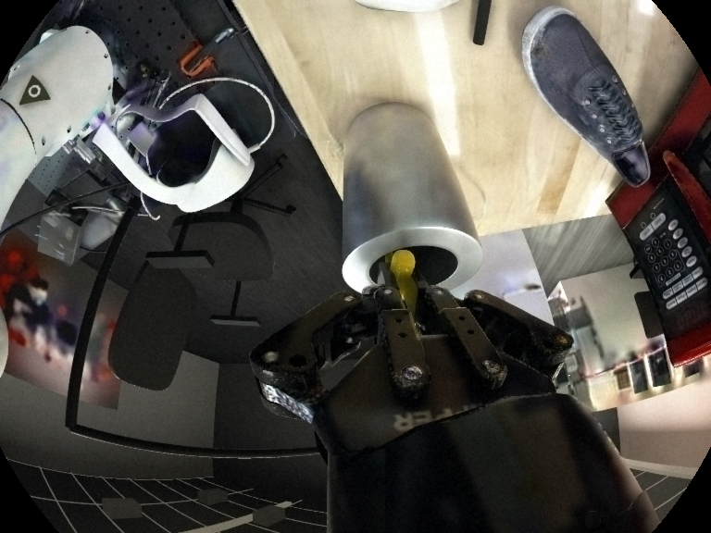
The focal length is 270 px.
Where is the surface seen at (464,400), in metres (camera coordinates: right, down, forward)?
(0.032, 0.039, 0.070)

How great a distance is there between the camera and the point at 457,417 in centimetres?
4.1

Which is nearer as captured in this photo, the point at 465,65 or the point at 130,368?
the point at 465,65

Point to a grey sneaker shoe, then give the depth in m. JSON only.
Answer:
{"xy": [571, 73], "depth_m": 0.135}

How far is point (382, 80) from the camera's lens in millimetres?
204

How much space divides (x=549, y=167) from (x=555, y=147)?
0.03m

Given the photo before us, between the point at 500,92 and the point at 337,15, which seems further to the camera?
the point at 500,92

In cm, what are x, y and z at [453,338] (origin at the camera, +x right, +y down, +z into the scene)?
(3.5, 2.6, 9.3)

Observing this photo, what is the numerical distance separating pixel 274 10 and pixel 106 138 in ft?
0.88

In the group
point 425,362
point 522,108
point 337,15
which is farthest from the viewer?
point 522,108

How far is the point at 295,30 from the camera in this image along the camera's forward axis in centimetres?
16.0

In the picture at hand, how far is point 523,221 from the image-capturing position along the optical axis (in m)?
0.37

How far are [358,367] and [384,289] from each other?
0.171 feet

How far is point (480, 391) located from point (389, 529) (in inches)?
2.16

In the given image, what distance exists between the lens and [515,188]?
1.030 ft

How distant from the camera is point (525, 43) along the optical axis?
0.447 feet

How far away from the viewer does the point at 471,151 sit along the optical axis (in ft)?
0.88

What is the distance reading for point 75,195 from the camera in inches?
14.43
